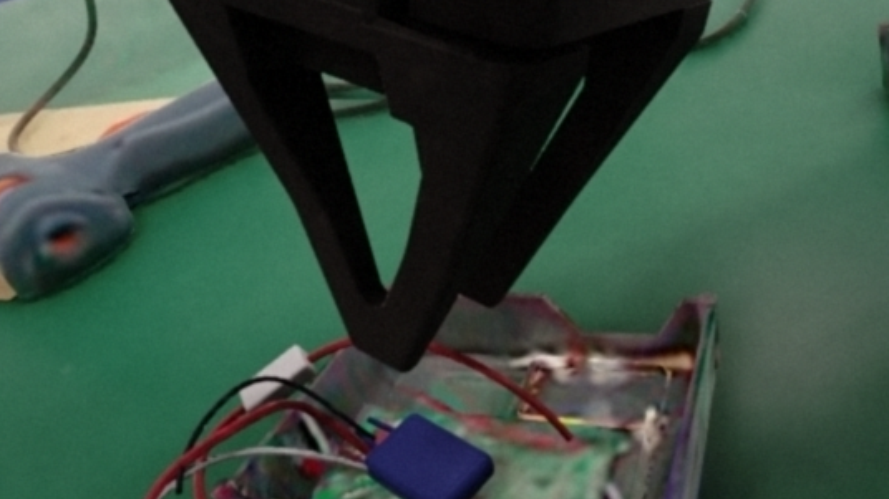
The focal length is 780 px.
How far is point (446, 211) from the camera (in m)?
0.117
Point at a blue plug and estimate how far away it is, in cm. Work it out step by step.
Location: (422, 448)
Opposite edges: (393, 495), (442, 426)
Span in the image = sqrt((442 - 393)**2 + (495 - 426)**2) = 85 px
Physical span ~ 1.8 cm
Distance = focal length * physical span / span in the image = 780 * 1.8 / 85 = 16.5 cm
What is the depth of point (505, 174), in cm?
11.3
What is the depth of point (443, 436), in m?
0.174
